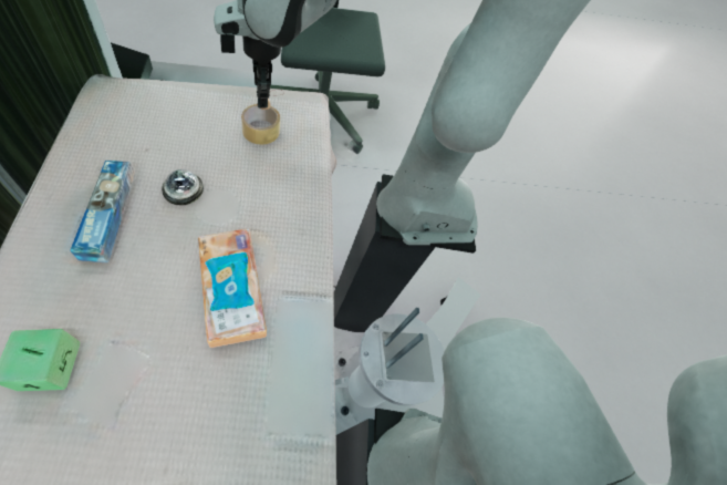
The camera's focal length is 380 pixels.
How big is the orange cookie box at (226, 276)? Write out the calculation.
Physical span ≈ 20.8 cm
Edges: (219, 232), (238, 341)
Span in pixels = √((238 − 219)² + (341 − 232)²) = 111 px
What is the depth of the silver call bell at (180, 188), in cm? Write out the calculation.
Physical span ≈ 7.7 cm
Edges: (168, 201), (195, 174)
Span in pixels = √((195 − 168)² + (201 − 174)²) = 38 px
Distance from the camera = focal length × physical span ÷ span in pixels = 380 × 7.7 ÷ 38 = 77.0 cm
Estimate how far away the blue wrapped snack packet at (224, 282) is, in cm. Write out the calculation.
Physical span ≈ 6.1 cm
Edges: (212, 284), (247, 279)
Span in pixels = √((247 − 212)² + (284 − 279)²) = 35 px
Distance from the camera = focal length × physical span ÷ span in pixels = 380 × 6.1 ÷ 35 = 66.2 cm
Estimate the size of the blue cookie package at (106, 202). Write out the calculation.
Physical span ≈ 21.6 cm
Edges: (87, 261), (120, 161)
Span in pixels = √((120 − 87)² + (261 − 161)²) = 105 px
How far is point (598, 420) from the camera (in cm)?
27.7
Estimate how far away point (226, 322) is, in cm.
63.9
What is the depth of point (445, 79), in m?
0.524
